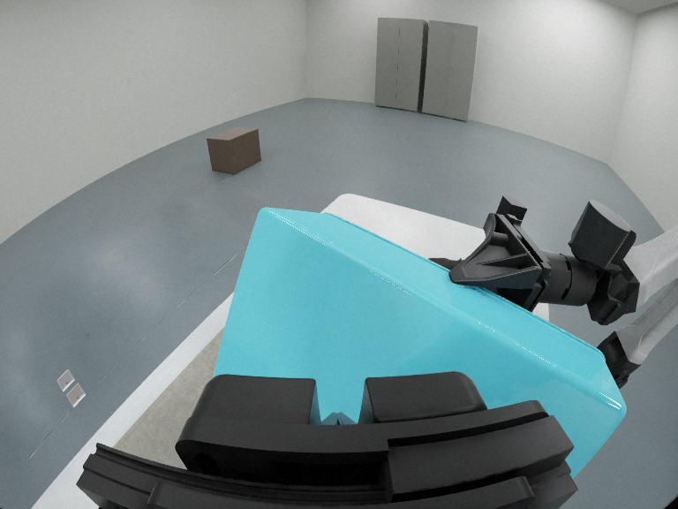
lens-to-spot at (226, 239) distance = 187.4cm
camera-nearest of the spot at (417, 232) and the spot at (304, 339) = the spot at (304, 339)
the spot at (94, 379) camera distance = 99.6cm
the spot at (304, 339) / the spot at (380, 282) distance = 7.5cm
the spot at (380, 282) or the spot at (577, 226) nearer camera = the spot at (380, 282)
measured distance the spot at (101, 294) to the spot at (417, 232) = 183.2cm
